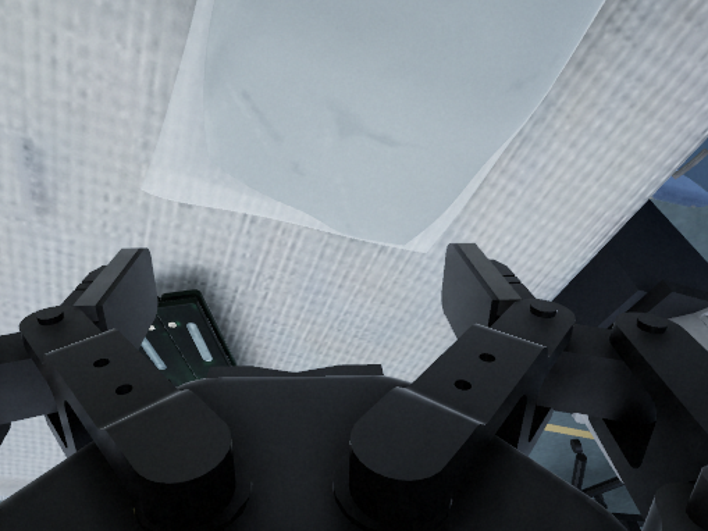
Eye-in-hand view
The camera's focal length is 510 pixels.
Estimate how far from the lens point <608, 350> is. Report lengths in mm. Around 105 millimetres.
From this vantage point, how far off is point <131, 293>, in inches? Around 4.9 inches.
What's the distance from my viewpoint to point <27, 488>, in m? Around 0.062 metres.
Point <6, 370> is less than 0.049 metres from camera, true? Nope.
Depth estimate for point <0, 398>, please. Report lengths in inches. Around 3.7 inches.
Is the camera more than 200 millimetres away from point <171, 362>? Yep.
